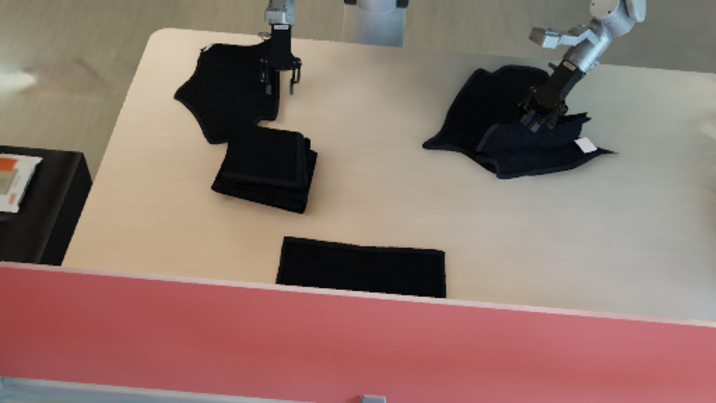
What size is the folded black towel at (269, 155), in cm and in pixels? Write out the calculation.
True size ~ 15.5 cm
Opposite edges: (226, 151), (305, 159)
Apparent size = sqrt((305 - 226)**2 + (159 - 151)**2) = 79 px
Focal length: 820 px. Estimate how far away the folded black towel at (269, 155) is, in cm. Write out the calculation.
Distance from the camera = focal length * true size / apparent size = 820 * 15.5 / 79 = 160.9 cm
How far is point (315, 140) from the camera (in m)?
1.737
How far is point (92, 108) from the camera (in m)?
2.814
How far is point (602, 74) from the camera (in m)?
1.923
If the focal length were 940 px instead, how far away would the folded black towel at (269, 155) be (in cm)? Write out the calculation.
Distance from the camera = focal length * true size / apparent size = 940 * 15.5 / 79 = 184.4 cm
